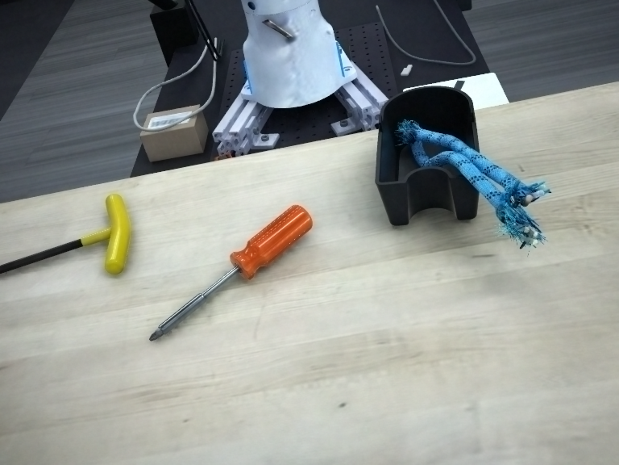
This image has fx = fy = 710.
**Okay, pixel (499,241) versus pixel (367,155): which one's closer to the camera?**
That would be pixel (499,241).

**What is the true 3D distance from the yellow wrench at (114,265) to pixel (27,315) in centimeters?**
Approximately 10 centimeters.

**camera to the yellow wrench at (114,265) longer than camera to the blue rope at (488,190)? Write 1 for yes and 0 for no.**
1

